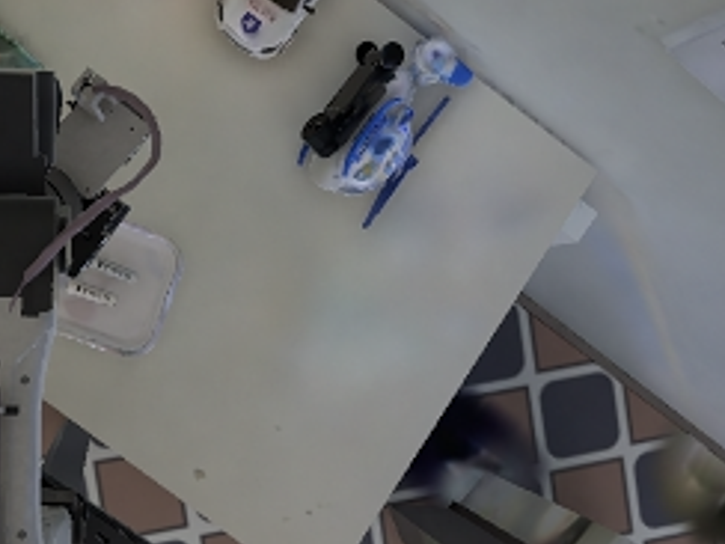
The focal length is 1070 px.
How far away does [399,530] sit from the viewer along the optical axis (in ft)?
6.034

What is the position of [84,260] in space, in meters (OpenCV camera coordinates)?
(-0.206, -0.009, 0.779)

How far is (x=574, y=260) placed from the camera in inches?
59.03

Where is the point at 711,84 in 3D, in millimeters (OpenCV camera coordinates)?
(265, -142, 846)

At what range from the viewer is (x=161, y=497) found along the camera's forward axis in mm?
1775

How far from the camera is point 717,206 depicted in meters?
1.049

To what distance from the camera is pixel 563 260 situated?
5.039 feet

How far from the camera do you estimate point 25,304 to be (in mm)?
589

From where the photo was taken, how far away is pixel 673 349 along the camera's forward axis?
62.33 inches

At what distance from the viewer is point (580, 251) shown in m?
1.446

